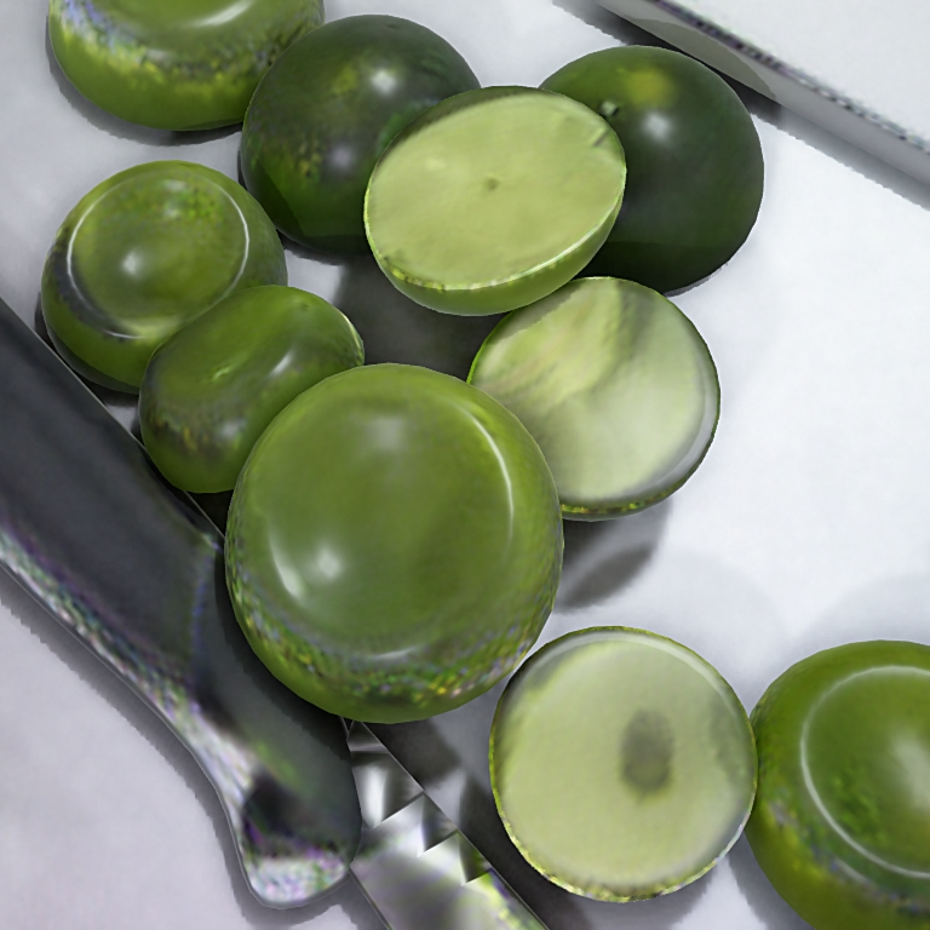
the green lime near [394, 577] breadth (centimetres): 5
